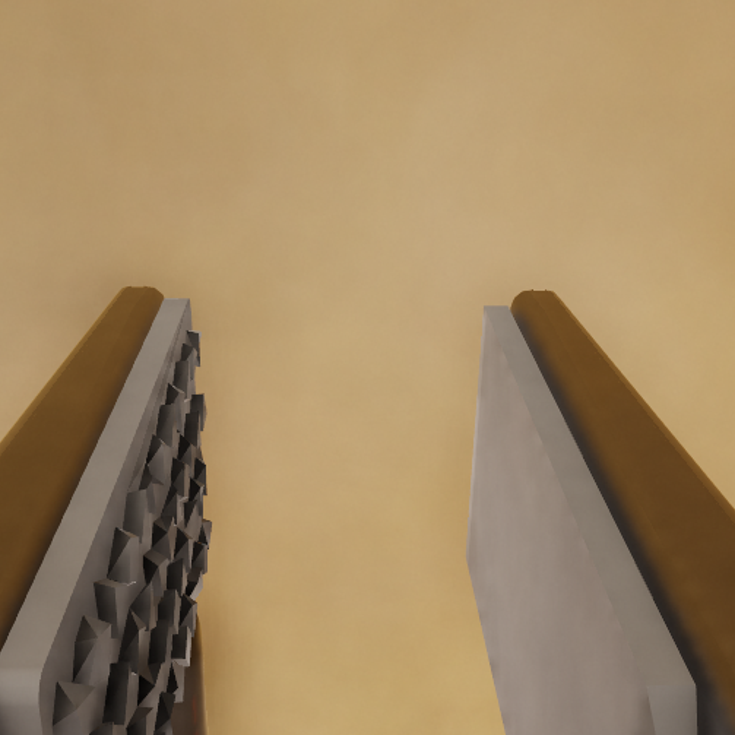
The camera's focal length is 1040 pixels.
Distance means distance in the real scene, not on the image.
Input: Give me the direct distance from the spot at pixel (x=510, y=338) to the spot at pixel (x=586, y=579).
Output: 0.03 meters.
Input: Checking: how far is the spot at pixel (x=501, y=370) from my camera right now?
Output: 0.08 meters.
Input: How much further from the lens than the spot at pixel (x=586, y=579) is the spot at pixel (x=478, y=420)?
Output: 0.04 meters.
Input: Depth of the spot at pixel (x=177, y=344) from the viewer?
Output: 0.08 meters.
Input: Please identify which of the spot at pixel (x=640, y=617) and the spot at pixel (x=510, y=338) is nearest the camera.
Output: The spot at pixel (x=640, y=617).
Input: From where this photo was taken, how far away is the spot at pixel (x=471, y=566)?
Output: 0.09 meters.
